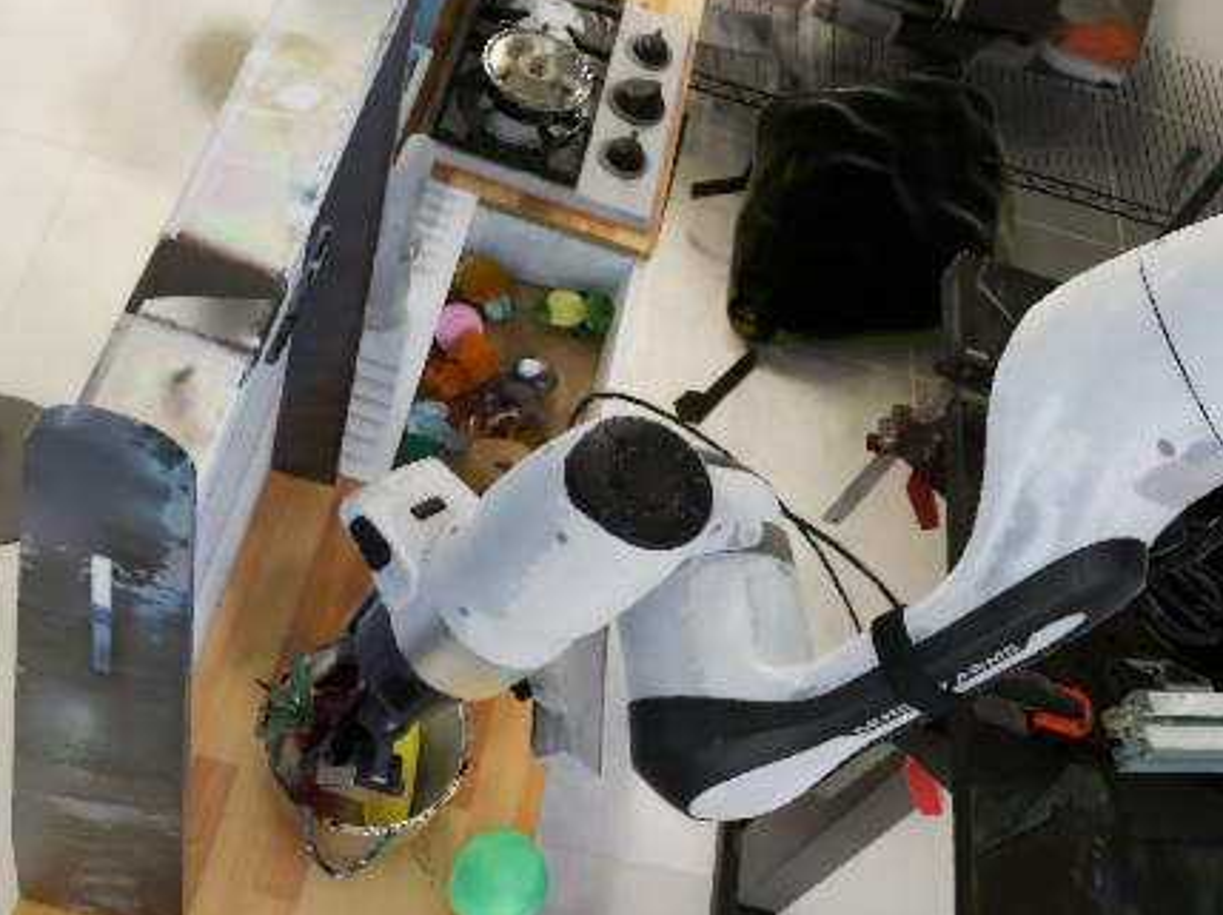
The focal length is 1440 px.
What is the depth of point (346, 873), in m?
0.846
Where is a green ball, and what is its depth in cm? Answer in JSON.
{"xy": [486, 879], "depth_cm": 87.5}
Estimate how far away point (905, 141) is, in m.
2.205
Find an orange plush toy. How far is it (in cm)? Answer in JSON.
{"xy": [480, 349], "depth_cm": 123.9}
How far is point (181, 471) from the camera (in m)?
0.459
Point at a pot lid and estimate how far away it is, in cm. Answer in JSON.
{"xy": [528, 58], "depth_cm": 129.1}
